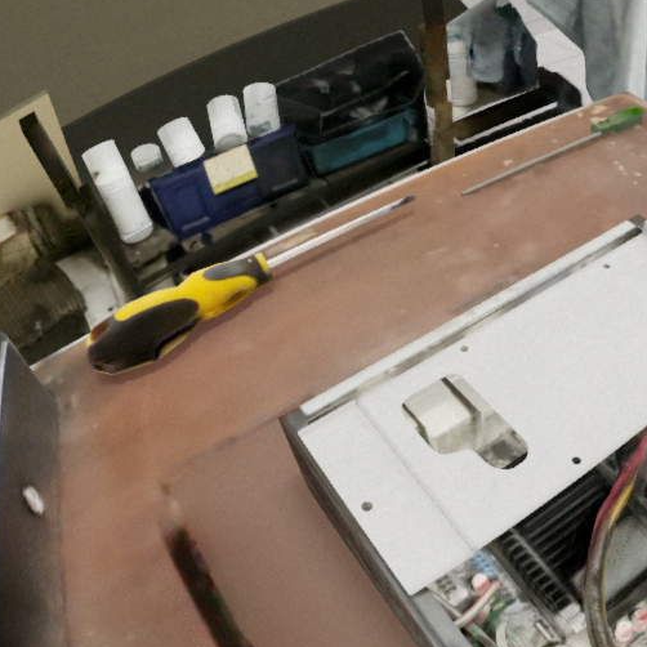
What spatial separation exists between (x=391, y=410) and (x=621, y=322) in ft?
0.33

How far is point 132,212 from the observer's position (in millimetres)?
1447

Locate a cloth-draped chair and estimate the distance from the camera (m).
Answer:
(634, 19), 0.954 m

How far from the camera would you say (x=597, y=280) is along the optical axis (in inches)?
9.85

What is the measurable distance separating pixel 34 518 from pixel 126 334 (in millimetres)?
109

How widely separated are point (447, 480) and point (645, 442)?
7.4cm

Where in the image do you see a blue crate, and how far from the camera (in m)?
(197, 199), 1.493 m

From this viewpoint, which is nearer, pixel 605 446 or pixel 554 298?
pixel 605 446

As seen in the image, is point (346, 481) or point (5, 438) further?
point (5, 438)

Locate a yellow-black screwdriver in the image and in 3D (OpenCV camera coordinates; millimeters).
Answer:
[150, 339], at (-92, 8, 329)

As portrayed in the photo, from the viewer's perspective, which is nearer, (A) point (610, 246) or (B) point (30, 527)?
(B) point (30, 527)

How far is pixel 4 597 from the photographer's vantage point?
20.8 cm

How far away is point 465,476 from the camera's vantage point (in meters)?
0.20

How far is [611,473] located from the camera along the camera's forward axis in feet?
0.70

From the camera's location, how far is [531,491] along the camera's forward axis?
19.3 centimetres

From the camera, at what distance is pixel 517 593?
0.704ft

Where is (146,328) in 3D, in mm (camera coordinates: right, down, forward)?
(-94, 2, 328)

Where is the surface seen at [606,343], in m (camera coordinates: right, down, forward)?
(0.109, 0.007, 0.227)

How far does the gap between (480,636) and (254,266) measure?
232 millimetres

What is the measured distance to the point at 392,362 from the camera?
0.24m
